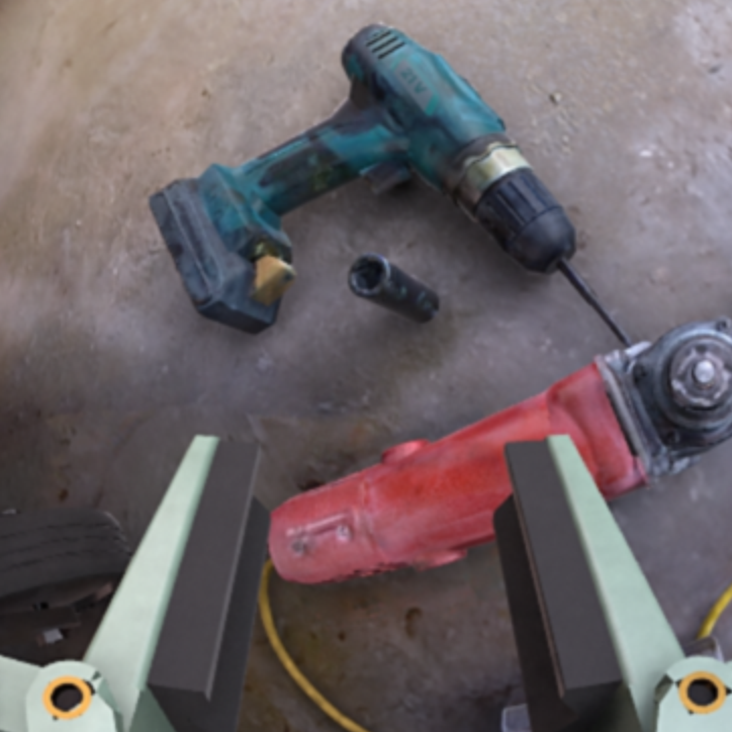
(1) What distance separates the teal cordless drill at <379, 116> from the red angle grinder at <360, 520> in metres?
Solution: 0.219
(2) What distance separates the black socket at <413, 308> from the spot at pixel <63, 146> in metres?
Solution: 0.423
(3) What distance separates the spot at pixel <646, 304> from the spot at pixel <29, 122> in metres?
Solution: 0.626
(4) What distance separates the spot at pixel <377, 108> from the spot at pixel <534, 257> in metres?
Solution: 0.127
(5) What distance separates the spot at pixel <130, 73> from the spot at pixel <308, 122> in metres?
Solution: 0.228
(6) Is the gap between the camera and the teal cordless drill at <379, 116> smaller than 0.2 m? True or false?
Solution: False
